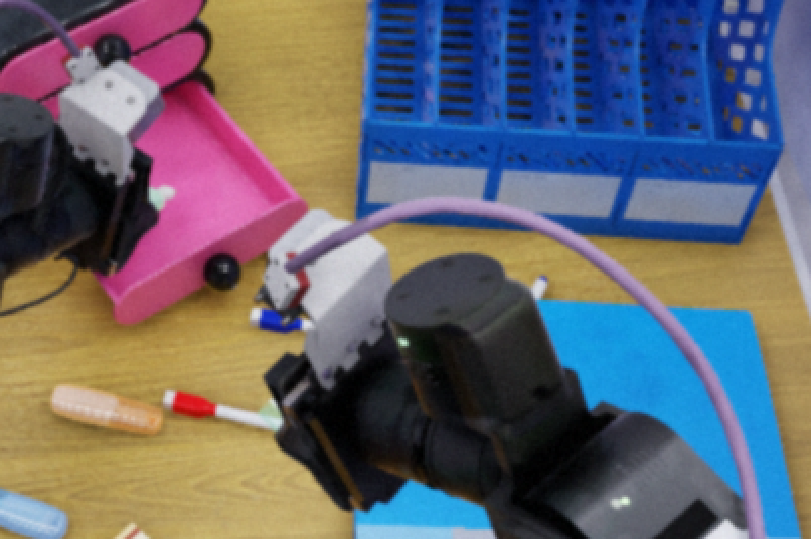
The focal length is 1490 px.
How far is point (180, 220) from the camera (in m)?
1.205
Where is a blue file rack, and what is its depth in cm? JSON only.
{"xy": [608, 196], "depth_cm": 116.8}
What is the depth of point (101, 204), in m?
1.045
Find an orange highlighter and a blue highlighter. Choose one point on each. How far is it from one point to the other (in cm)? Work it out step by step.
Orange highlighter: at (97, 409), depth ~ 110.7 cm
Blue highlighter: at (15, 515), depth ~ 105.9 cm
Gap across the image ~ 8.9 cm
Depth gap = 110.7 - 105.9 = 4.8 cm
Straight-line distance = sqrt(gap across the image**2 + depth gap**2) = sqrt(8.9**2 + 4.8**2) = 10.1 cm
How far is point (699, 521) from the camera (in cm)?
63.0
